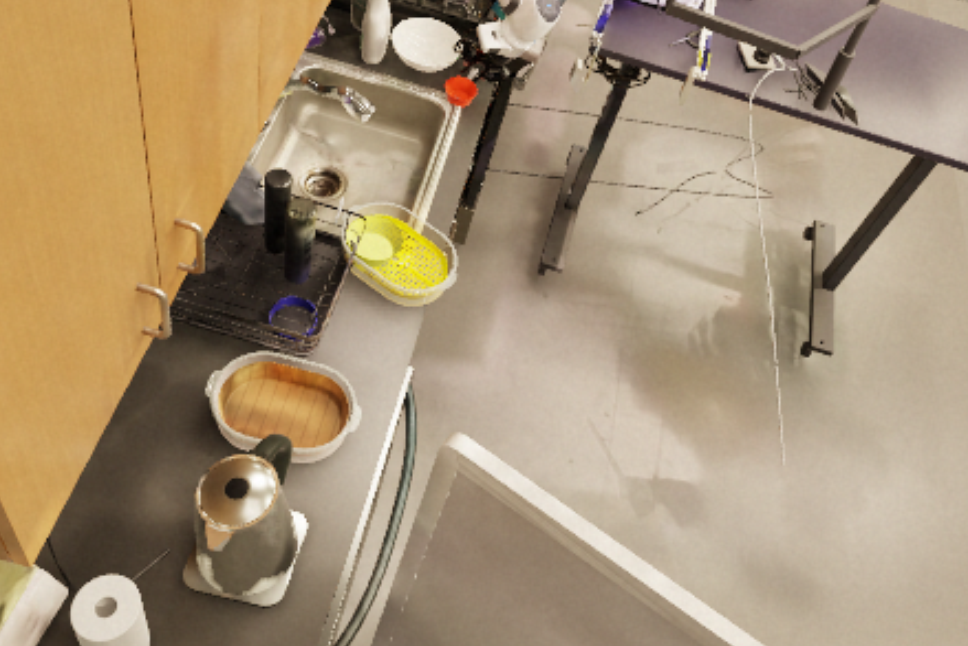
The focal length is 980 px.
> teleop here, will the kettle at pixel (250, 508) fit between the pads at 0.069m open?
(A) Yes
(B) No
(B)
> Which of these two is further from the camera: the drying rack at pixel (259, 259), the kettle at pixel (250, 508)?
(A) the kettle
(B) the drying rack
(B)
